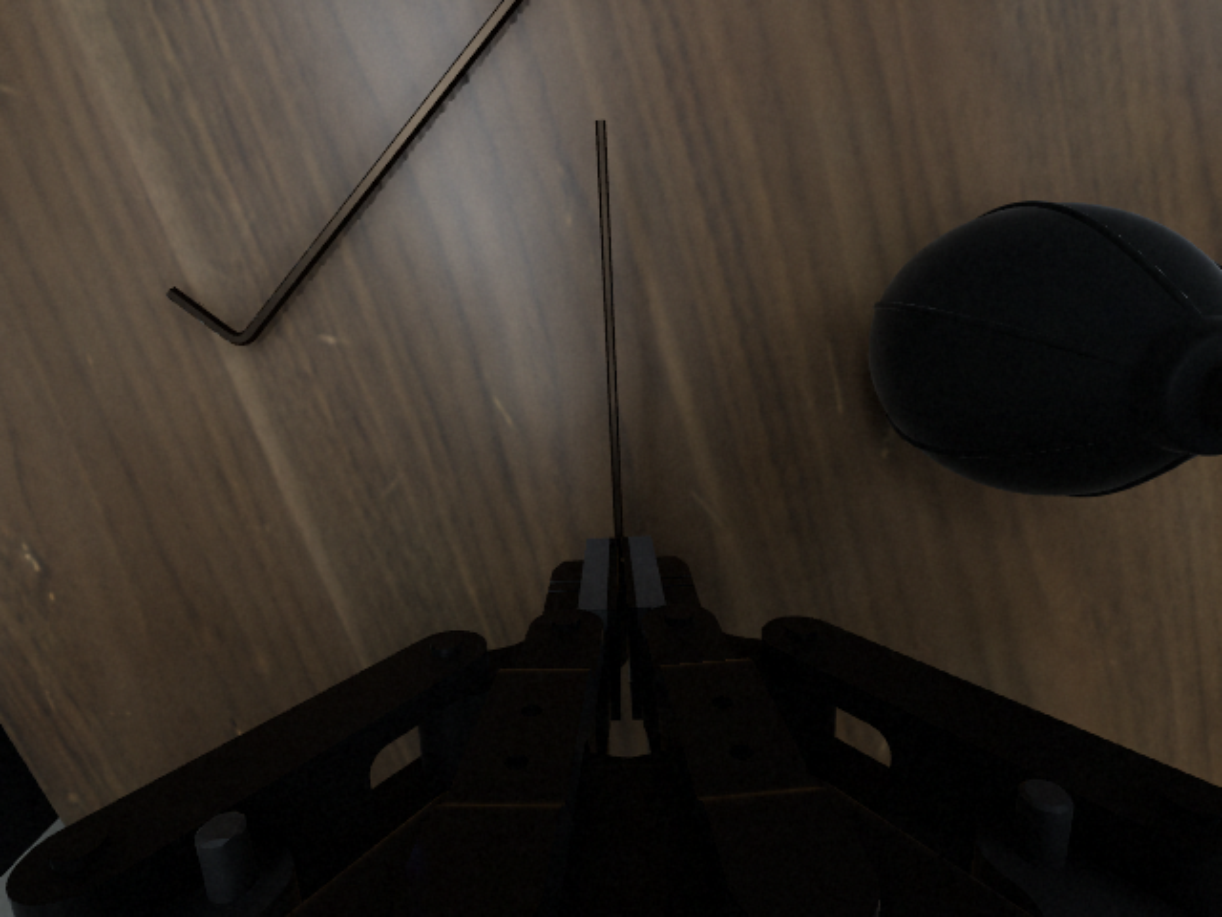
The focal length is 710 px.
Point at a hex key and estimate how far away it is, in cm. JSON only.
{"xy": [489, 25], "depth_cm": 15.6}
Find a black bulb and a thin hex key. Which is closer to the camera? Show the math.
Black bulb: at (1089, 379), depth ≈ 9.8 cm
Thin hex key: at (602, 165), depth ≈ 13.6 cm
Comparison: 9.8 < 13.6
Closer: black bulb
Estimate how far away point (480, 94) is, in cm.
16.2
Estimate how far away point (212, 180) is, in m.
0.167
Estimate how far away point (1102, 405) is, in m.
0.098
